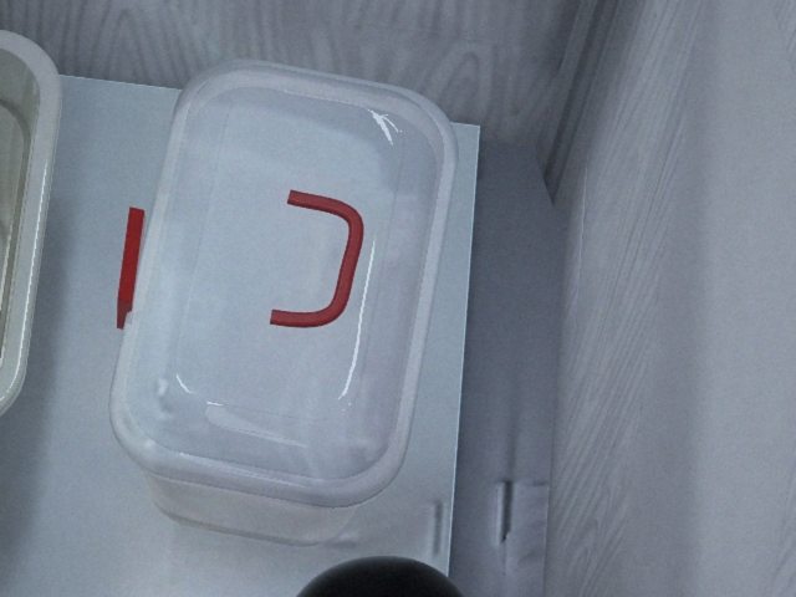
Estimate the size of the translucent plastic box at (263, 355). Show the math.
Real span ≈ 25.5 cm
Opposite edges: (232, 534), (314, 69)
Apparent span = √((314 − 232)² + (534 − 69)²) = 472 px
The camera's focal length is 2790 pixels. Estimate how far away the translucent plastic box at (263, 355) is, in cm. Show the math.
Depth = focal length × real span ÷ apparent span = 2790 × 25.5 ÷ 472 = 150.7 cm
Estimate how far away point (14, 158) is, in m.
1.538
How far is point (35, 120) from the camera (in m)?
1.478
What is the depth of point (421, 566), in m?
1.407
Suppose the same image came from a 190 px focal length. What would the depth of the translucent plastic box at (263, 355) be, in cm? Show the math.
Depth = focal length × real span ÷ apparent span = 190 × 25.5 ÷ 472 = 10.3 cm
